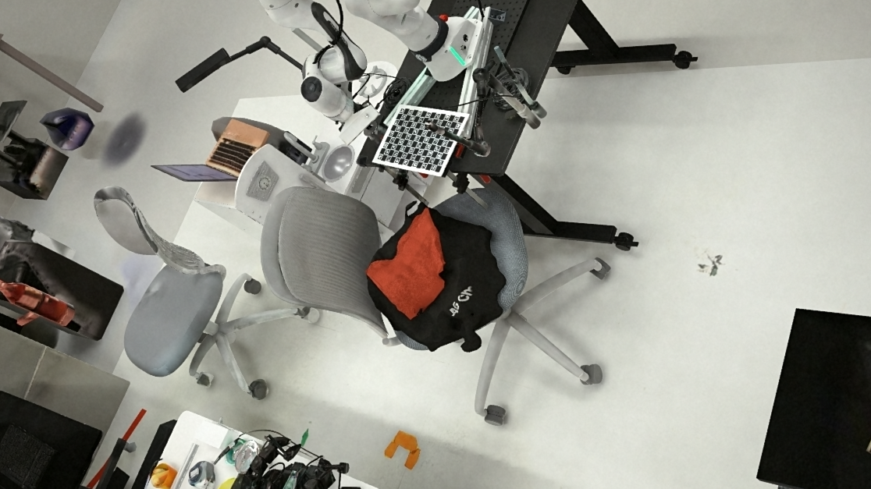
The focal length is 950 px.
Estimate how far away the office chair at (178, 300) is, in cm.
391.4
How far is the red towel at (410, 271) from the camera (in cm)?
275.1
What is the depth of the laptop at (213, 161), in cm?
332.5
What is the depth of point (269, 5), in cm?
252.7
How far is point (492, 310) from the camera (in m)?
2.70
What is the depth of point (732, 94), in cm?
324.6
